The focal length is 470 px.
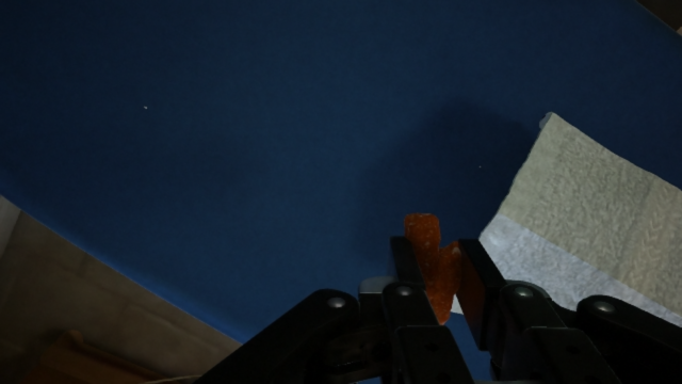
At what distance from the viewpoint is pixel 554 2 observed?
0.296 meters

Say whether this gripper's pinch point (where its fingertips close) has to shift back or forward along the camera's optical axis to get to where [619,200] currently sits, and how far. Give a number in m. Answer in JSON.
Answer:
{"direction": "forward", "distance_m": 0.064}

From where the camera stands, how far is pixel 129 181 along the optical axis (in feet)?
1.047

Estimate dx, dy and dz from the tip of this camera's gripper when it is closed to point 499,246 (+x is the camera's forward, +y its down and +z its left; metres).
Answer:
(0.065, 0.002, -0.046)

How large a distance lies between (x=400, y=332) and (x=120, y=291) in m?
1.438

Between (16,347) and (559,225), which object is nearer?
(559,225)

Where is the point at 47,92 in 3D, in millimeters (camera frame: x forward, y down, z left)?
(304, -64, 189)

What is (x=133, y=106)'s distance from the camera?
1.006 ft

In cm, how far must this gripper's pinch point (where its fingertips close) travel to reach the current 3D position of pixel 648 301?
12.7

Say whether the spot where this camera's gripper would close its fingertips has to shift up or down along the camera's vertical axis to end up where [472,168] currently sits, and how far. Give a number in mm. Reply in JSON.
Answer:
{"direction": "up", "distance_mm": 42}

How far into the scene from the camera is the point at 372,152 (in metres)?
0.316

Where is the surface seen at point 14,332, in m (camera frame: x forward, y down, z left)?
(1.403, 0.416, 0.970)

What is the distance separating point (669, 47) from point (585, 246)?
17.1 cm

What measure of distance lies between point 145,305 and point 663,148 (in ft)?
4.460

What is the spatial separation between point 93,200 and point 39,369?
3.902 feet

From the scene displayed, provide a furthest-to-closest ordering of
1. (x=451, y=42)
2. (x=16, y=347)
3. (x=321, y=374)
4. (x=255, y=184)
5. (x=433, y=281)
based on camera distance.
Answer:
(x=16, y=347) → (x=255, y=184) → (x=451, y=42) → (x=433, y=281) → (x=321, y=374)

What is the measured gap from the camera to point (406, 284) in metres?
0.127

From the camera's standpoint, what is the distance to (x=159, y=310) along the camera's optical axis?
1373mm

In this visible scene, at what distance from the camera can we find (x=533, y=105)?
310 millimetres

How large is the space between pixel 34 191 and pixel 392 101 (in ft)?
0.818

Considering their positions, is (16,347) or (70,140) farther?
(16,347)

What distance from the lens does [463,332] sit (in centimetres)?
35.0

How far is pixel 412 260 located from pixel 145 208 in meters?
0.236

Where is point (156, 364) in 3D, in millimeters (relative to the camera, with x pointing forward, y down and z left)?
(1423, 519, 557)

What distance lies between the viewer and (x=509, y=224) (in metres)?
0.228

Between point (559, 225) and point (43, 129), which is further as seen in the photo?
point (43, 129)

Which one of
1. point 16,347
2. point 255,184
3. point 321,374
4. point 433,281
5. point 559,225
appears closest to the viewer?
point 321,374
